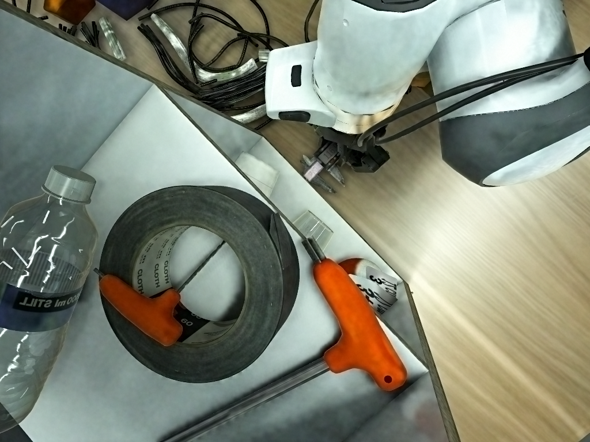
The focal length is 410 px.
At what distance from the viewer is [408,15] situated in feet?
0.783

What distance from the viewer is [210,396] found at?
316 millimetres

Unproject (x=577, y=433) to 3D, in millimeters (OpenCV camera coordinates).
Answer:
(382, 287, 558)

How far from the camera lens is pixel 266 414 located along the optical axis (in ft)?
1.012

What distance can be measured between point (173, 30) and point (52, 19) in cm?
21.5

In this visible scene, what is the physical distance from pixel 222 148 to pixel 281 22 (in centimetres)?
22.7

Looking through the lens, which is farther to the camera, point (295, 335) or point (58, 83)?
point (295, 335)

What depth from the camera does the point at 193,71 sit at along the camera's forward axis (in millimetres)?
600

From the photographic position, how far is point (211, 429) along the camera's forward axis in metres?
0.307

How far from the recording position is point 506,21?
0.878 ft

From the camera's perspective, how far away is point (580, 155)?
288mm

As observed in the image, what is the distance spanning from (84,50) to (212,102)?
1.245ft

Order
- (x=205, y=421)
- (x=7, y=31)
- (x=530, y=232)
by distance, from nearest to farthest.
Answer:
(x=7, y=31) → (x=205, y=421) → (x=530, y=232)

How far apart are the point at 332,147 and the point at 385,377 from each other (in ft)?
1.238

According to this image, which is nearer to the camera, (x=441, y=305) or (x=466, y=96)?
(x=466, y=96)

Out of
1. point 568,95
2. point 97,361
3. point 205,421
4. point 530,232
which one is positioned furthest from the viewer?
point 530,232

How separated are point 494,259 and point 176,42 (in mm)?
553

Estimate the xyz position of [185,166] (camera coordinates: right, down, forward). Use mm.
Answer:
(-82, -41, 307)

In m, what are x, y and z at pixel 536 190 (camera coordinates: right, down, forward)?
(0.321, -0.040, 0.547)

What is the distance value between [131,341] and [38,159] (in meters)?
0.138

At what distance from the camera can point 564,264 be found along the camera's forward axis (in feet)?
1.794

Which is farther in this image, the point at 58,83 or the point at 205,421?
the point at 205,421

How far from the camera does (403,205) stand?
0.582 meters
